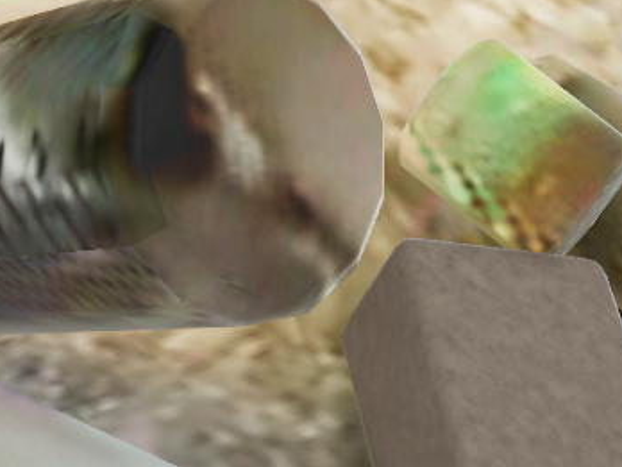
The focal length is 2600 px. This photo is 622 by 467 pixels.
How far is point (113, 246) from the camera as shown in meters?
0.379

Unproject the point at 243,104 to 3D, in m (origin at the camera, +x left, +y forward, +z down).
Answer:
(0.010, 0.385, -0.019)

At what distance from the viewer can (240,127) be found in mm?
384

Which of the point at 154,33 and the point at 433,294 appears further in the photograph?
the point at 433,294

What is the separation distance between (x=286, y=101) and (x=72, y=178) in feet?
0.114

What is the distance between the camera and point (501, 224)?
0.455 meters

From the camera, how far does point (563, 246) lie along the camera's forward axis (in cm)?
45.9

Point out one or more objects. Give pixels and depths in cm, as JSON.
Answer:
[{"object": "small green-brown block", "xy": [478, 147], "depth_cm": 45.2}]

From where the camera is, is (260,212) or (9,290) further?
(9,290)

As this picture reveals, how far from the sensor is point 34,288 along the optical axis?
1.329 feet

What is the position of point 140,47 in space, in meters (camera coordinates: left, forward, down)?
(0.025, 0.377, -0.027)

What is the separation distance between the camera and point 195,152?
0.379 meters

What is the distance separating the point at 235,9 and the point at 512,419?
8.6 centimetres

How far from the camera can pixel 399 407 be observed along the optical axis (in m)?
0.434

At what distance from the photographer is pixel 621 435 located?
431 millimetres
